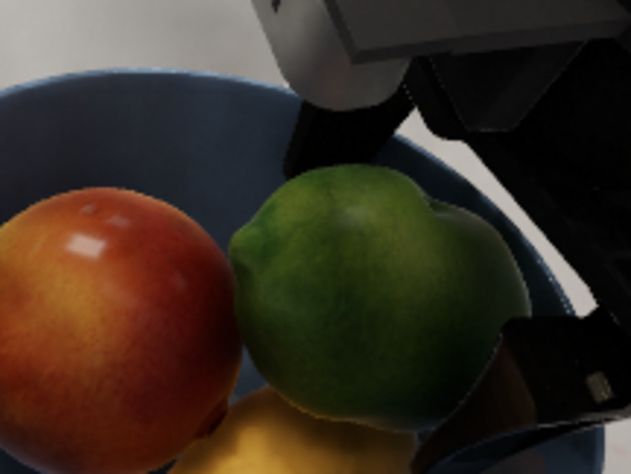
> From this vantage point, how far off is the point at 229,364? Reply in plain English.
The point at 229,364 appears at a camera distance of 35.8 centimeters.
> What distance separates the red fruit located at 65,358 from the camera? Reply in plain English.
In this image, the depth of the red fruit located at 65,358 is roughly 33.3 centimeters.
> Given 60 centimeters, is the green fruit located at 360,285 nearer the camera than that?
Yes.
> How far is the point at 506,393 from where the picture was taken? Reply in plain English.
The point at 506,393 has a depth from the camera of 30.0 centimeters.
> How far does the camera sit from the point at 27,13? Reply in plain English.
The distance from the camera to the point at 27,13 is 56.1 centimeters.
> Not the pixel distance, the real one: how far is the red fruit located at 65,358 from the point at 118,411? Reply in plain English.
The straight-line distance between the red fruit located at 65,358 and the point at 118,411 is 1.9 centimeters.
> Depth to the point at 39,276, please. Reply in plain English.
From the lens, the point at 39,276 is about 33.8 centimeters away.
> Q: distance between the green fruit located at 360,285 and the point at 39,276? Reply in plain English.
The estimated distance from the point at 39,276 to the green fruit located at 360,285 is 7.9 centimeters.
